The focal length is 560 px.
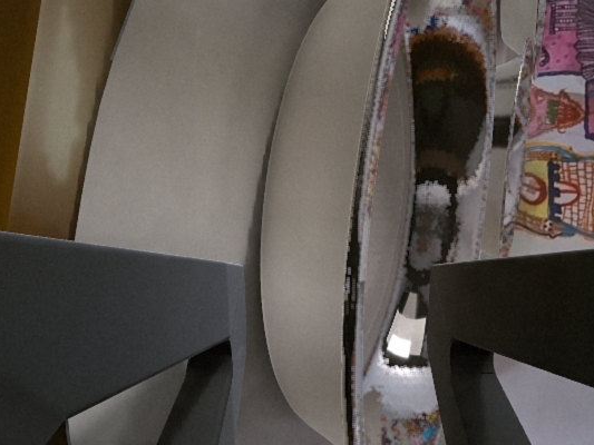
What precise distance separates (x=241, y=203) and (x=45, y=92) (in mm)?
44

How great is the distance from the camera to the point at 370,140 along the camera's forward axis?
78 mm

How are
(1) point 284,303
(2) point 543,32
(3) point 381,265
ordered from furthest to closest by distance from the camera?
(2) point 543,32
(3) point 381,265
(1) point 284,303

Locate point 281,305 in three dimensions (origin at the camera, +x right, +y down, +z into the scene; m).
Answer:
(-0.003, 0.016, 0.106)

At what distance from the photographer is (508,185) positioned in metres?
0.443

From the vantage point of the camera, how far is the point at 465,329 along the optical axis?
0.067m

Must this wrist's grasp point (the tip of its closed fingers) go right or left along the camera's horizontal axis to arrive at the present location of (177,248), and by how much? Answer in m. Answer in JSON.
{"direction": "left", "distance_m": 0.024}

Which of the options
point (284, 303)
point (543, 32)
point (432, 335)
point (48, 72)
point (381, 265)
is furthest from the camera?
point (543, 32)

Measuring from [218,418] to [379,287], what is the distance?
0.404 ft

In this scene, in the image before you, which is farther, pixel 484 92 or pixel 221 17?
pixel 484 92

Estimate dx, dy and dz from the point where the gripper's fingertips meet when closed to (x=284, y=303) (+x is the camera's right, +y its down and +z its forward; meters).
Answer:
(-0.009, 0.002, 0.016)

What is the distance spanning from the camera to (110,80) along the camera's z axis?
0.227 ft

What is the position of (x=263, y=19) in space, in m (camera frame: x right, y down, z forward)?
(-0.006, -0.037, 0.102)

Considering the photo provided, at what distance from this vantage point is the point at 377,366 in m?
0.189

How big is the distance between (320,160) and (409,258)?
0.125 metres

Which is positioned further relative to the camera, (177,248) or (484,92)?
(484,92)

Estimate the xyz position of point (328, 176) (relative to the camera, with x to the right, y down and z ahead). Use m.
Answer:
(0.005, -0.008, 0.095)

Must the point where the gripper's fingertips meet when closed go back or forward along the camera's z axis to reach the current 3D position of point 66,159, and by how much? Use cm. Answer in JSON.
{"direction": "back", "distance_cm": 2.2}

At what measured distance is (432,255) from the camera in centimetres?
21.3

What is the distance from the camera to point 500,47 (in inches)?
17.74

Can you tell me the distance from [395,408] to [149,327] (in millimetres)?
147

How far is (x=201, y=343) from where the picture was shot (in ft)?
0.192

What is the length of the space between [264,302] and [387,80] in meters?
0.049

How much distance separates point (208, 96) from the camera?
8.9 centimetres

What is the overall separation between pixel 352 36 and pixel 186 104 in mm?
36

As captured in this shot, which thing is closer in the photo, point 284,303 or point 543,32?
point 284,303

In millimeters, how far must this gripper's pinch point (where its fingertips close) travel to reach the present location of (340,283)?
5
